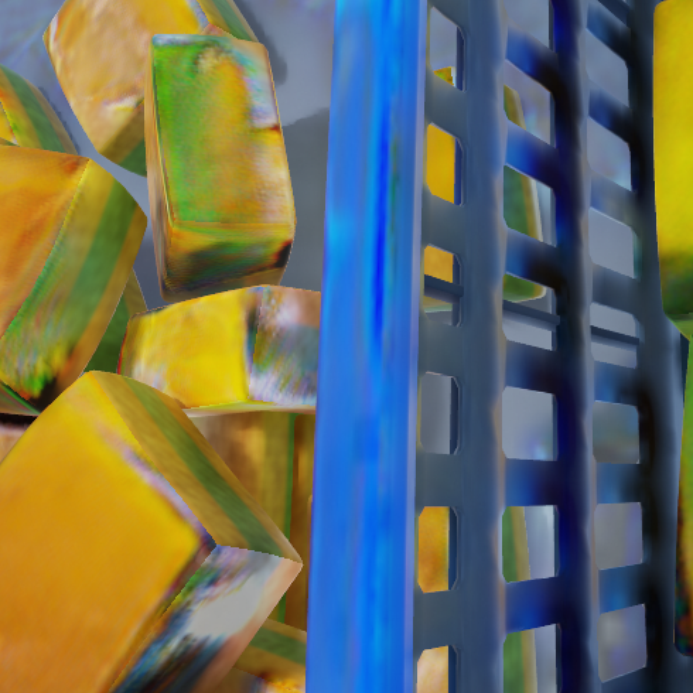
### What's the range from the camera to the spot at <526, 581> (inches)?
9.9 inches

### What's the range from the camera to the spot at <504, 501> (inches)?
9.7 inches

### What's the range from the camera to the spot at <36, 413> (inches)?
14.8 inches

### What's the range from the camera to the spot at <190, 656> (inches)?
12.0 inches

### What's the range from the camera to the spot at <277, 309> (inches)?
13.5 inches

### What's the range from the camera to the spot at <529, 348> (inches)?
10.3 inches

